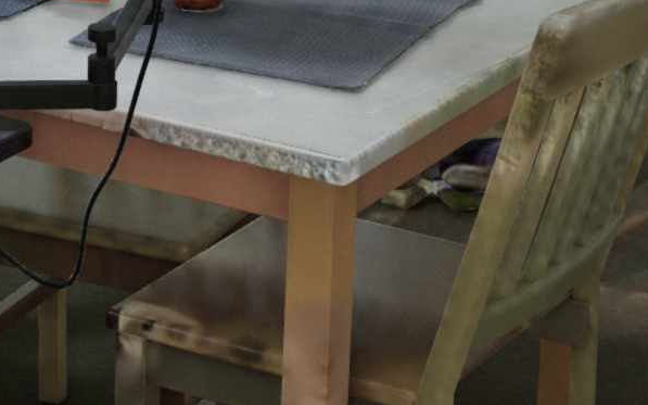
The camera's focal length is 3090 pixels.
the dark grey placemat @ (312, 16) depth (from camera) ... 338 cm
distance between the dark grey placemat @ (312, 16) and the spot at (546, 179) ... 39 cm
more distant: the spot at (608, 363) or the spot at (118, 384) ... the spot at (608, 363)
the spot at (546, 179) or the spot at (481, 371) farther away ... the spot at (481, 371)
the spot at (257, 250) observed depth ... 355 cm
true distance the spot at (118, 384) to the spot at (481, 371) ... 105 cm
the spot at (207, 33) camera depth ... 332 cm
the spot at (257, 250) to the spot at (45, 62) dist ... 44 cm
